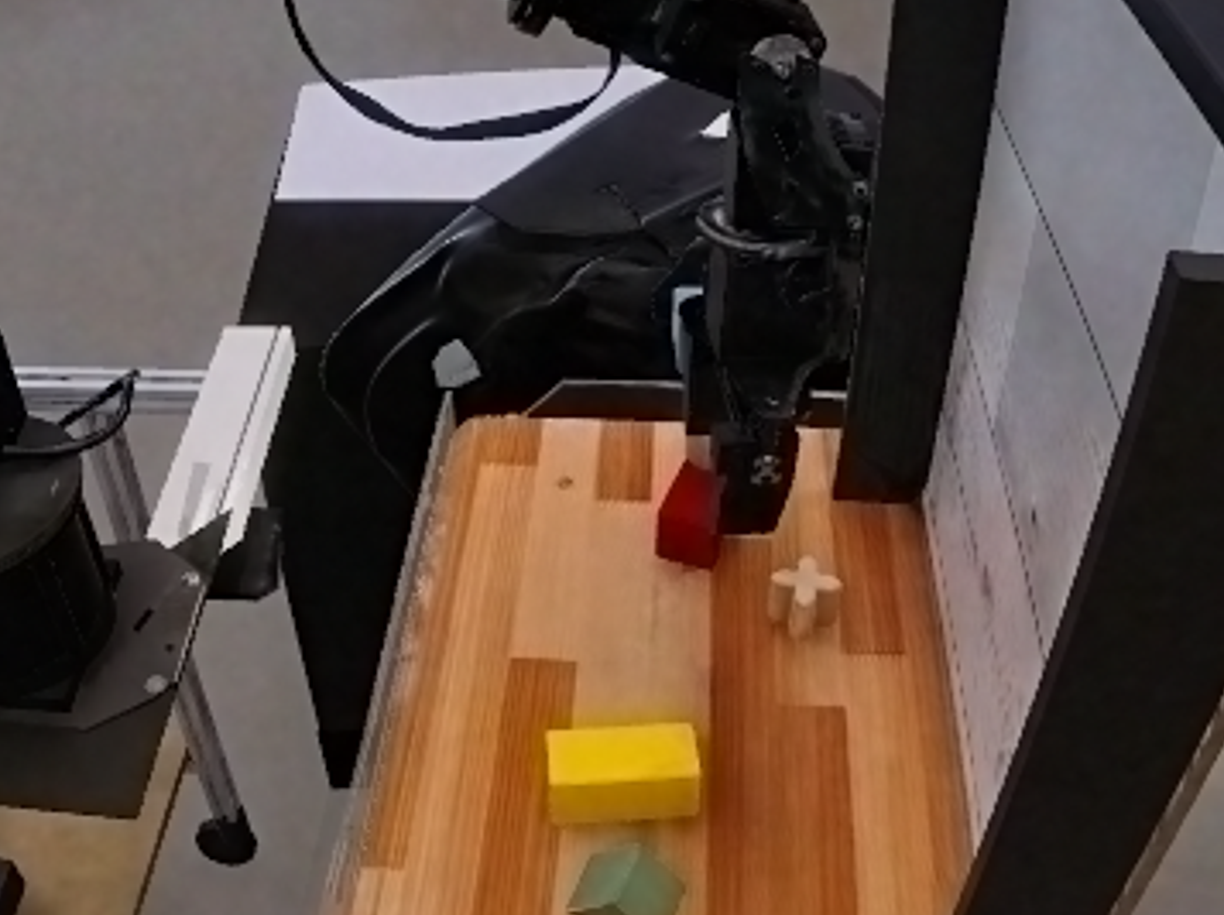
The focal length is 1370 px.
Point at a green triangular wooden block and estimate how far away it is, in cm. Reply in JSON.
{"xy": [605, 892], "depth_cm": 50.6}
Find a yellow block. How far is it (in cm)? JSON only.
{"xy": [670, 783], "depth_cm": 53.1}
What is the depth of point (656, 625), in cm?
63.0
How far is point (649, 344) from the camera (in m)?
0.863
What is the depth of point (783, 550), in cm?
66.3
